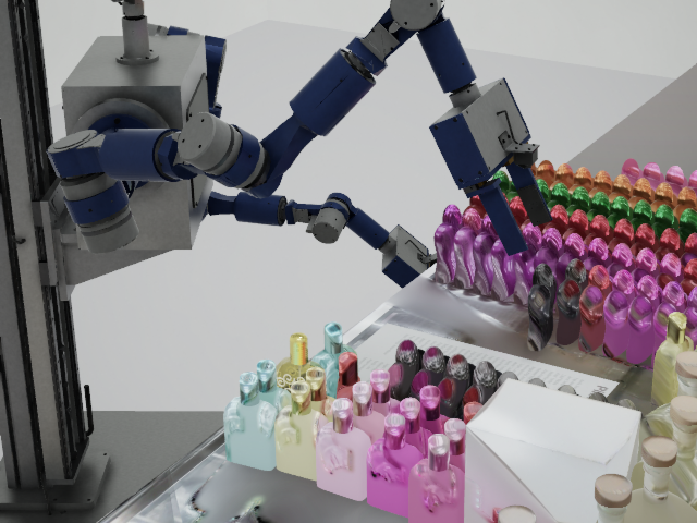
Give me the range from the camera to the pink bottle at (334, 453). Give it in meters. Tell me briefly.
1.50 m or so.

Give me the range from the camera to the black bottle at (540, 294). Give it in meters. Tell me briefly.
1.78 m or so.

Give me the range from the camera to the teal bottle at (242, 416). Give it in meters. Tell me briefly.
1.55 m or so.

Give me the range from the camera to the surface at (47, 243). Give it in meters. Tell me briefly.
2.26 m or so.

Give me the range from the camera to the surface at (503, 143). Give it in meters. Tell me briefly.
1.67 m or so.

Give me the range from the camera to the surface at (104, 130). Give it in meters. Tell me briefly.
2.06 m or so.

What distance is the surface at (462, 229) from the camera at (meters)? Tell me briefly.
Roughly 1.97 m.

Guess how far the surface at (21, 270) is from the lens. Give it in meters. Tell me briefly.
Maybe 2.29 m.

